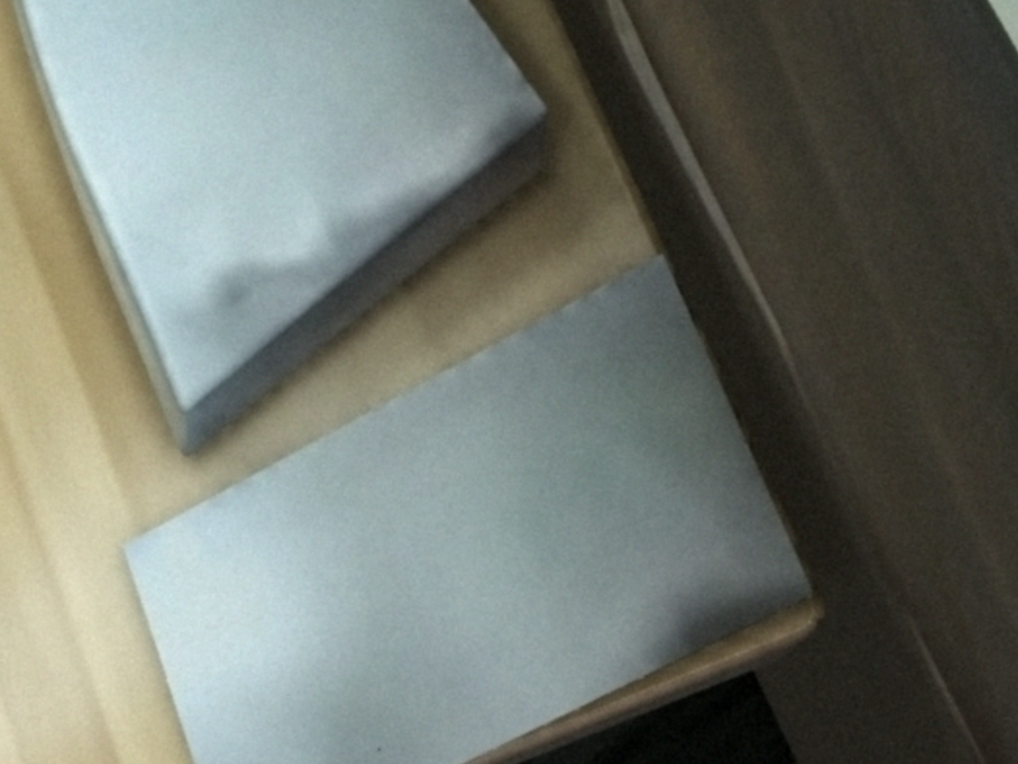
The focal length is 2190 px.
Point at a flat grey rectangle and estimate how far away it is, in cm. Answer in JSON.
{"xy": [318, 623], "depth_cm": 65.0}
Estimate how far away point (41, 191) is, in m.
0.702
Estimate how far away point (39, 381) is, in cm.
67.8
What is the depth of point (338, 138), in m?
0.670
